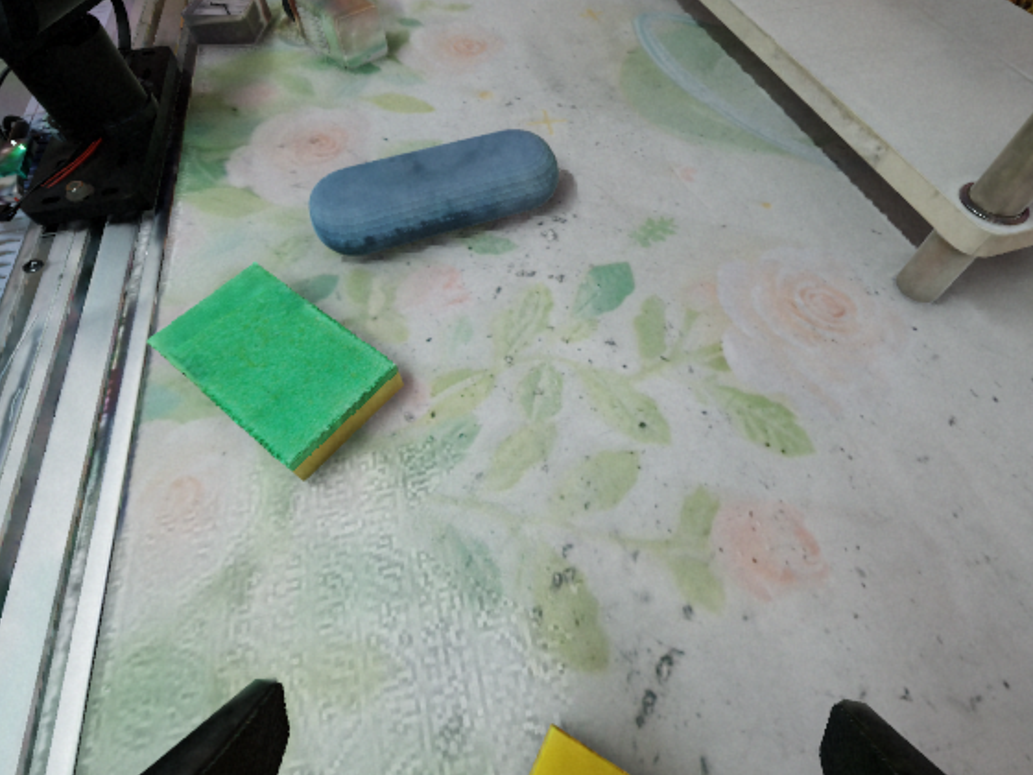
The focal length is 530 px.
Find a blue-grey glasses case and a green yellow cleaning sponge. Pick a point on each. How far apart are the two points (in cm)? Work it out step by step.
Blue-grey glasses case: pixel (469, 181), depth ≈ 32.1 cm
Green yellow cleaning sponge: pixel (253, 360), depth ≈ 26.5 cm
Difference across the image ≈ 14.8 cm
Depth difference = 32.1 − 26.5 = 5.6 cm
Straight-line distance = √(difference across the image² + depth difference²) = √(14.8² + 5.6²) = 15.8 cm
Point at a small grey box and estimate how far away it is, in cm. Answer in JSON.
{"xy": [225, 15], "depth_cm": 46.0}
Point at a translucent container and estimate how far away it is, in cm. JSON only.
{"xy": [314, 6], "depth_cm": 43.3}
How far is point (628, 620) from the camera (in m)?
0.22
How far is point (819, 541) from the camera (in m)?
0.24
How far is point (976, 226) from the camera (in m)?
0.26
